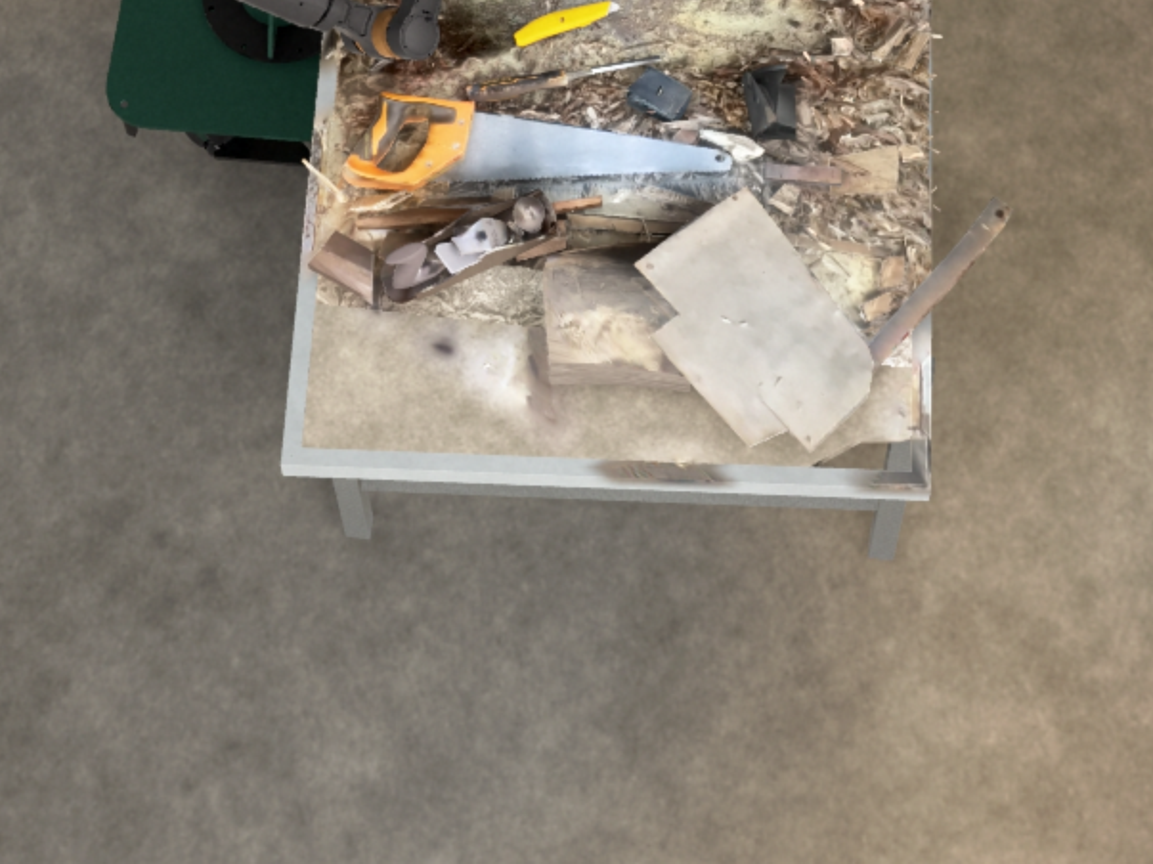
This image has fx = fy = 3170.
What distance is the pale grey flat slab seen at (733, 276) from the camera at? 4.10 m.
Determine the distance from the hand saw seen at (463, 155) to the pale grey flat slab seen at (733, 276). 0.41 m.
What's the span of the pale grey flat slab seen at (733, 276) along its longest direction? 0.33 m.
